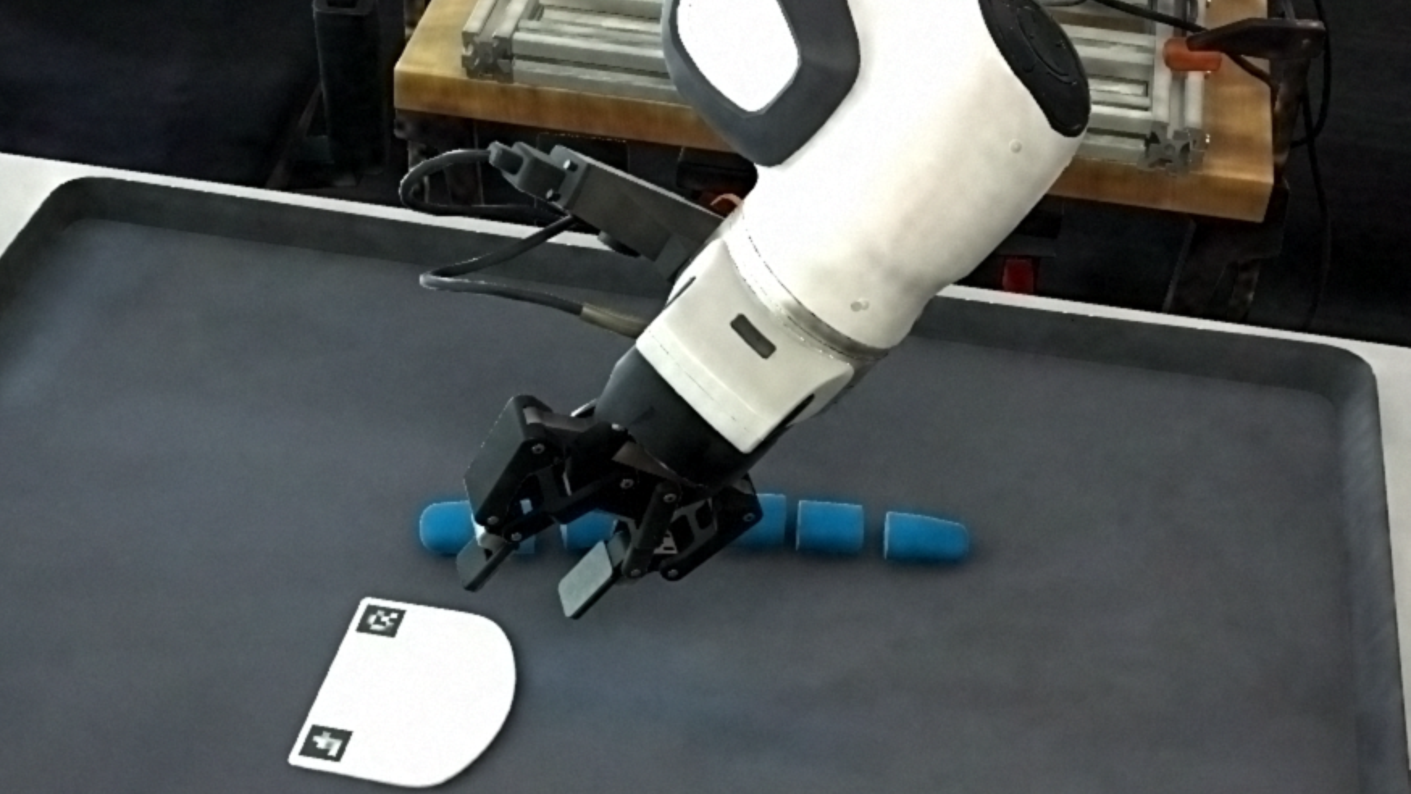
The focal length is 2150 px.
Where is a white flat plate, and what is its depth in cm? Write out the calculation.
Location: (410, 686)
Endpoints: (326, 678), (508, 714)
Size in the image = sqrt((508 - 326)^2 + (714 - 678)^2) = 186 px
Real size ≈ 9.4 cm
Distance = focal length * real size / size in the image = 2150 * 9.4 / 186 = 108.7 cm
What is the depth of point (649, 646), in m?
1.083
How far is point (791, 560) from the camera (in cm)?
113.3
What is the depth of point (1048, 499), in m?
1.174
